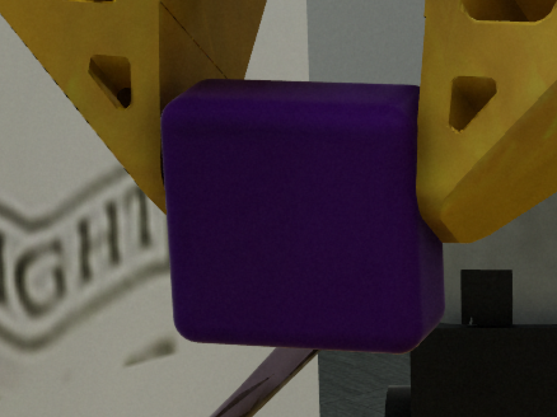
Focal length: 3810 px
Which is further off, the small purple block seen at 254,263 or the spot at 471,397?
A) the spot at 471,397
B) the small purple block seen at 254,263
A
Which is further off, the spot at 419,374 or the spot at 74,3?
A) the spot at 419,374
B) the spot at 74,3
A
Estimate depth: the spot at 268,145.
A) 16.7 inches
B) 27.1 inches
A
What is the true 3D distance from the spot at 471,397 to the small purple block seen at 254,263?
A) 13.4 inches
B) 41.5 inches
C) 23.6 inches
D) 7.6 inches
A
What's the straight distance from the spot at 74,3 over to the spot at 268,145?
1.2 inches
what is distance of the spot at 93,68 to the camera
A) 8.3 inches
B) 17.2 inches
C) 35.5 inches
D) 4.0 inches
B
